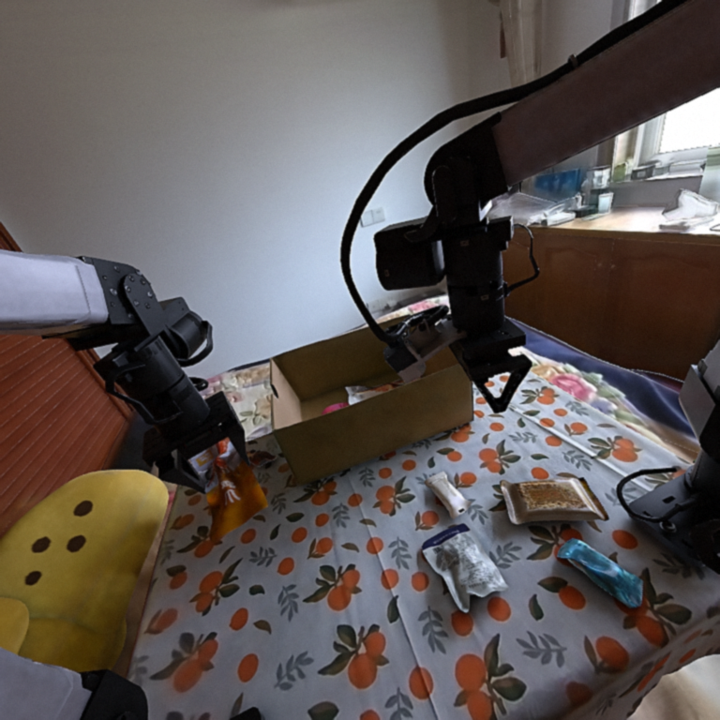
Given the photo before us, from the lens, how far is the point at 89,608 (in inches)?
20.70

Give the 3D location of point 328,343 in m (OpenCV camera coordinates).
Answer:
(-0.066, -0.035, 0.669)

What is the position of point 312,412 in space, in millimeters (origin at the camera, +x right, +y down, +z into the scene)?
(-100, 110, 669)

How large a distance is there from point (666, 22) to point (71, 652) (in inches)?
37.67

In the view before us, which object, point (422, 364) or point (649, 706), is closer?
point (422, 364)

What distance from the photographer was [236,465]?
41.6 cm

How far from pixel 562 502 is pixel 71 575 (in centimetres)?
76.8

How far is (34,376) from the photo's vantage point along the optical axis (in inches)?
33.45

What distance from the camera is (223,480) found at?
398 mm

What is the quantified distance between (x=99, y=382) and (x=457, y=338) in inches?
49.12

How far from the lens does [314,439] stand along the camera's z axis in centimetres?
46.5

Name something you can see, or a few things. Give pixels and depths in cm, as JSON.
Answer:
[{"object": "blue wrapped candy", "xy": [630, 592], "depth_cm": 30.1}, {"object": "small white snack pack", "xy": [457, 504], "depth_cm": 41.0}, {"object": "dark blue bedding", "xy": [656, 409], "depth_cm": 80.6}, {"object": "sesame bar pack", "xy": [517, 495], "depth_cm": 39.9}]

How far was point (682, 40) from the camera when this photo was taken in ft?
0.635

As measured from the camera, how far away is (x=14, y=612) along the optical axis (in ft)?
1.529

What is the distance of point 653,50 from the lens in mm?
200

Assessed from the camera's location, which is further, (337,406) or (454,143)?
(337,406)

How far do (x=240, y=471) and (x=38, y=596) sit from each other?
0.444 meters

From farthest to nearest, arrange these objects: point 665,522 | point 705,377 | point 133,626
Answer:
1. point 133,626
2. point 665,522
3. point 705,377
